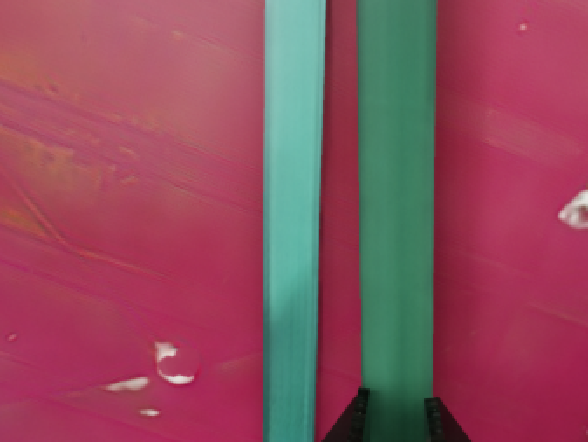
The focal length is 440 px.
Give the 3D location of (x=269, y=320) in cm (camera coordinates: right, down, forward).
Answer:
(-0.5, 2.9, 13.6)

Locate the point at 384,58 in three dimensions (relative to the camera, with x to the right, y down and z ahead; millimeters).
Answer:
(19, -34, 88)

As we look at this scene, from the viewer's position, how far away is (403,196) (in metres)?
0.093

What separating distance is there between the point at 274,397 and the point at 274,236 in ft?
0.166

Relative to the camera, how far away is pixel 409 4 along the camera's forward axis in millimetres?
85

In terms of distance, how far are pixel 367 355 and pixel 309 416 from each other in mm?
49

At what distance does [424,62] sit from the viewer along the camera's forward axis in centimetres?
8.6

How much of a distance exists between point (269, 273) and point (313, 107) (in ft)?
0.161

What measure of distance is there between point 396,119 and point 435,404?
62mm

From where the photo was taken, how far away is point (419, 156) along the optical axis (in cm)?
9.0

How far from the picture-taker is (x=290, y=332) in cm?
13.6

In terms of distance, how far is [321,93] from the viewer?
0.120 meters

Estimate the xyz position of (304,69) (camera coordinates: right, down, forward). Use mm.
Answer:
(4, -41, 120)

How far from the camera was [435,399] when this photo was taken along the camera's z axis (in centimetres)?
9.6

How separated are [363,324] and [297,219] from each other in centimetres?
4.0

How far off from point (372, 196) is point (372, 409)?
51 millimetres

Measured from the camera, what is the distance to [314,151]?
12.3cm

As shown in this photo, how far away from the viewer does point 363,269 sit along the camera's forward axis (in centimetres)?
9.8
